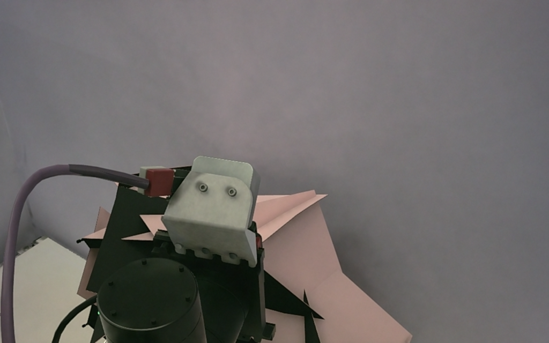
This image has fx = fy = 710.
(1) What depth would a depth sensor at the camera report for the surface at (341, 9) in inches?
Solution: Its depth is about 25.8 inches.
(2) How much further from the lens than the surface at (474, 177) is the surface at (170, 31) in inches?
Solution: Depth difference is 6.5 inches.
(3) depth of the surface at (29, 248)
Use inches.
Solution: Around 49.0 inches.
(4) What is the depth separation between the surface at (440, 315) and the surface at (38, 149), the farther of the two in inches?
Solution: About 15.1 inches.
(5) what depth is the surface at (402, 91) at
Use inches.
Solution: Its depth is about 25.8 inches.
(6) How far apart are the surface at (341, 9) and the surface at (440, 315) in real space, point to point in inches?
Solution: They're about 13.3 inches apart.
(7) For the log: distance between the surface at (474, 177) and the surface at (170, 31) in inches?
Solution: The distance is about 15.0 inches.
